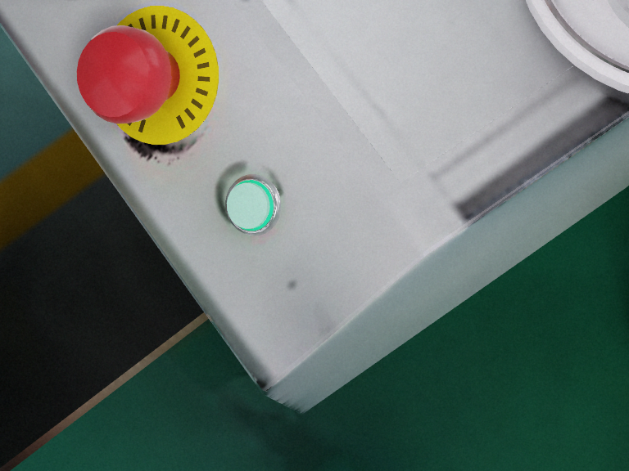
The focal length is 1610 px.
Measured in 3D, the distance from the spot at (169,388) to the pale green button located at (240,204) is 0.132 m.
The distance separating the red stop button located at (138,65) and the spot at (27,399) is roughly 0.915 m.
As the crow flies, the spot at (26,346) to the spot at (534,166) is 0.942 m.
Of the spot at (169,388) and the red stop button located at (138,65), the camera is farther from the spot at (169,388).
Relative to the camera, the spot at (120,275) is deeper than the pale green button located at (240,204) by 0.895 m.
